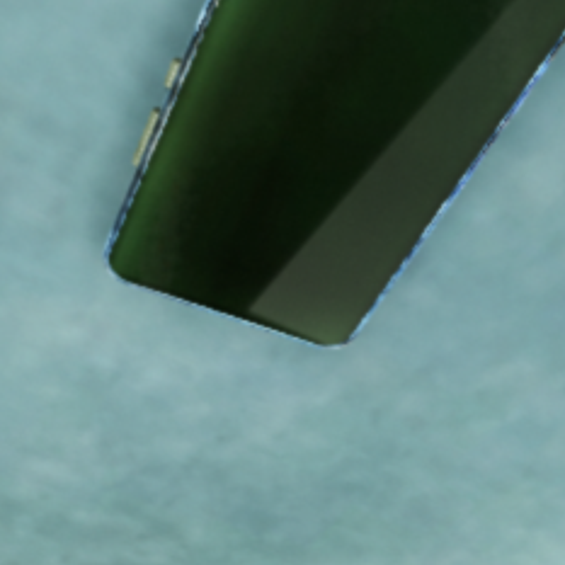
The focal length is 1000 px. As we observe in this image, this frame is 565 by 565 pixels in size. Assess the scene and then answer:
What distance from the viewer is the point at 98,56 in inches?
9.48

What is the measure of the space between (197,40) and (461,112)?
2.49 inches

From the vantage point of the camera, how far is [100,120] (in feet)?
0.83

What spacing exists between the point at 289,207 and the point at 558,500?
0.17m

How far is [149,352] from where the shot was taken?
315 mm

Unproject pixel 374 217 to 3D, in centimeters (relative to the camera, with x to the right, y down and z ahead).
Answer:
(2.4, -1.7, 25.7)

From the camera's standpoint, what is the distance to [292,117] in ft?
0.78

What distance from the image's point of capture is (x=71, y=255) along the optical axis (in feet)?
0.94

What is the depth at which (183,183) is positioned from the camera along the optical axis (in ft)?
0.83

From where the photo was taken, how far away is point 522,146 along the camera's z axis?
0.25 m

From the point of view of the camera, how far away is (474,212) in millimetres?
266

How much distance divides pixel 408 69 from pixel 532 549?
0.23 m

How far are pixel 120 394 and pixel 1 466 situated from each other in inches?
2.52

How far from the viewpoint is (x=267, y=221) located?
261 millimetres

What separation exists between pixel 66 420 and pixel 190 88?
0.492ft

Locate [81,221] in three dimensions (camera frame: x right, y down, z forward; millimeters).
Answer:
(-55, -17, 278)

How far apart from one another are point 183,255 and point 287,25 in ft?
0.25

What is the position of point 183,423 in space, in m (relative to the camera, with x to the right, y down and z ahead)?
(-0.033, 0.047, 0.339)
